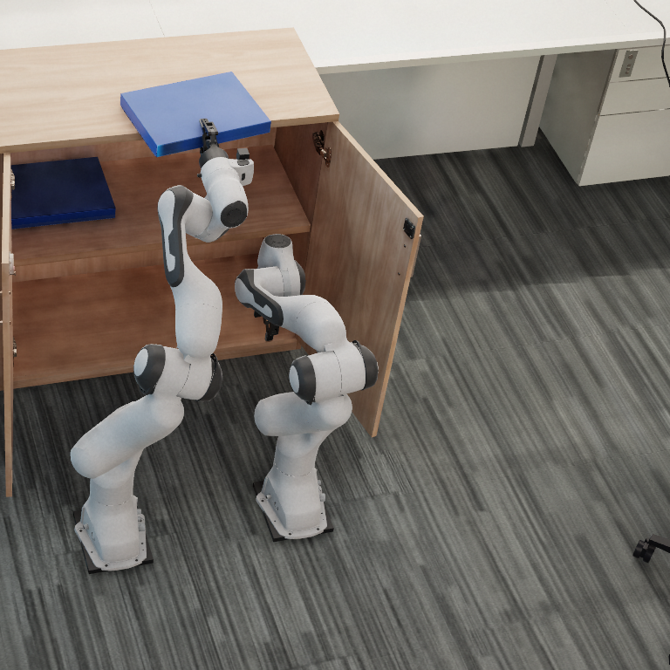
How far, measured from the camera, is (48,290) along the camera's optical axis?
4800mm

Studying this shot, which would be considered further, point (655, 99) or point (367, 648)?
point (655, 99)

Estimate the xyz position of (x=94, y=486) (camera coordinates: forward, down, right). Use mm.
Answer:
(4072, 387, -615)

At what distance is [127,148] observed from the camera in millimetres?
4598

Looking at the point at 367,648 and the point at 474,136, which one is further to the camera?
the point at 474,136

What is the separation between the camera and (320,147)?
431.0 centimetres

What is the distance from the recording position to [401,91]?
5357 millimetres

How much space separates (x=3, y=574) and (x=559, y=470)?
1600 mm

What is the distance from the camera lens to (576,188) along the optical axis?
5593mm

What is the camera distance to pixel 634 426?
187.90 inches

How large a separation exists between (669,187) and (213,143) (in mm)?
2274

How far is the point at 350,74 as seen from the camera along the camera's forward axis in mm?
5240

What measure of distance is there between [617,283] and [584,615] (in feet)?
4.575

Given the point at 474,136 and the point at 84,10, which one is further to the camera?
the point at 474,136

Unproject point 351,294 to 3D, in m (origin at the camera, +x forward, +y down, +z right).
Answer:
(4.400, -0.112, 0.045)

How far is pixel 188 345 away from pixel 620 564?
1437mm

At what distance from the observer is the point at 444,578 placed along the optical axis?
4260 millimetres

